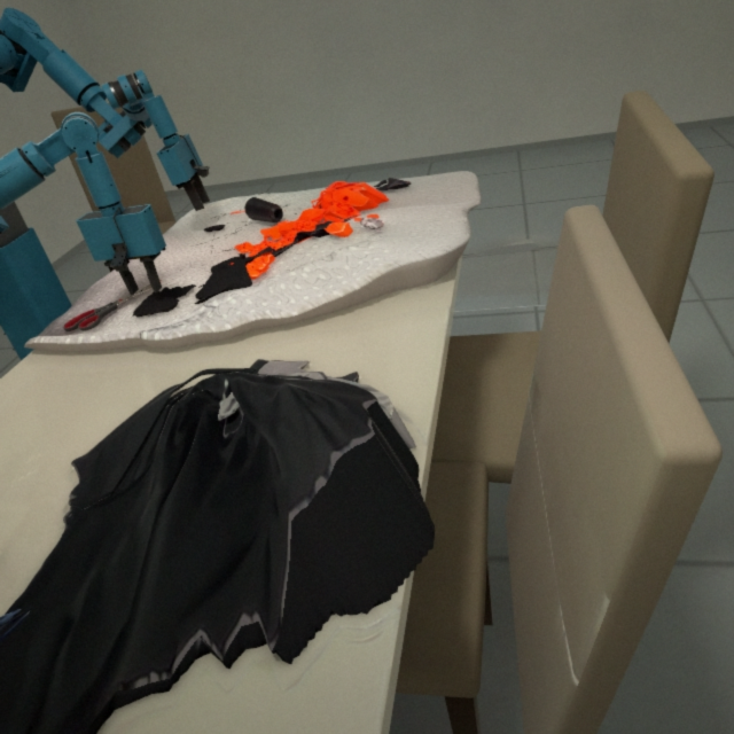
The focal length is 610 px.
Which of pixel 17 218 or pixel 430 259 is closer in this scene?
pixel 430 259

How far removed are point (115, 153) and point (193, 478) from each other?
1263 millimetres

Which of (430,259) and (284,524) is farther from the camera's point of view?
(430,259)

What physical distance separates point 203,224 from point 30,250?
0.454m

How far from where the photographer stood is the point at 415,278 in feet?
3.756

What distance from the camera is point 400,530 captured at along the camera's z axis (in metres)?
0.662

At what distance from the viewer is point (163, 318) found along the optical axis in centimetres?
119.3

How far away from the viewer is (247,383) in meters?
0.875

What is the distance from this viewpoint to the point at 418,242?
1.178 meters

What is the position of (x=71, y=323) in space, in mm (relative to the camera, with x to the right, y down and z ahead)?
(-614, -89, 1274)

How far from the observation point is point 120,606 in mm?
641

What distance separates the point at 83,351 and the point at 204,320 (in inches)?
10.74

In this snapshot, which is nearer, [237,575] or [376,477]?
[237,575]

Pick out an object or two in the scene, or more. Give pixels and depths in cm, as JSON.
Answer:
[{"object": "large black garment remnant", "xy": [217, 561], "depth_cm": 67.1}, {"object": "black thread cone", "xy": [259, 205], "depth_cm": 157.5}, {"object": "joined orange rosettes", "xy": [302, 224], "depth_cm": 145.0}]

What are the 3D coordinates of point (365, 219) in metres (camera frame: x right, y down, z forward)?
(-0.004, -0.318, 1.322)

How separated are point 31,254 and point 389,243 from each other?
103.4 centimetres

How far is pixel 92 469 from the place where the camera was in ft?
2.824

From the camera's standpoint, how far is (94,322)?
1240 mm
